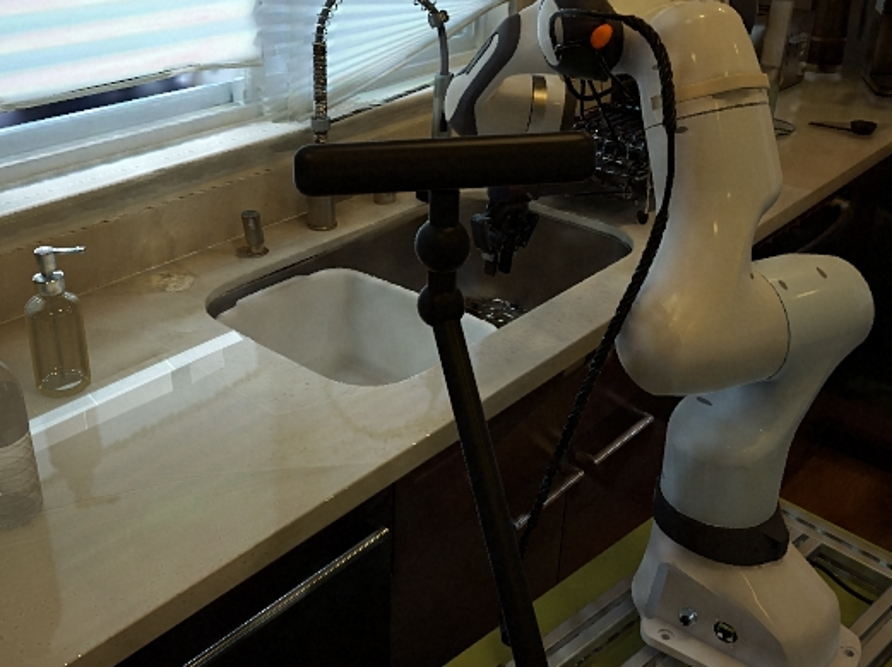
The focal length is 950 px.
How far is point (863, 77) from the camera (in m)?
2.58
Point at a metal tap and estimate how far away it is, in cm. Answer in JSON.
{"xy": [322, 118], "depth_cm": 161.2}
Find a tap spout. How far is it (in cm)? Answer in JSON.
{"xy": [442, 88], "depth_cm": 150.2}
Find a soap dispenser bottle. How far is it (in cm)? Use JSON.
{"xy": [50, 322], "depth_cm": 115.2}
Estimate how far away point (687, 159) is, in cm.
85.3
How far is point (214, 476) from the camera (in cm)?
105.1
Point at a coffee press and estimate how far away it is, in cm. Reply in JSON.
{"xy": [829, 60], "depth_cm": 264.9}
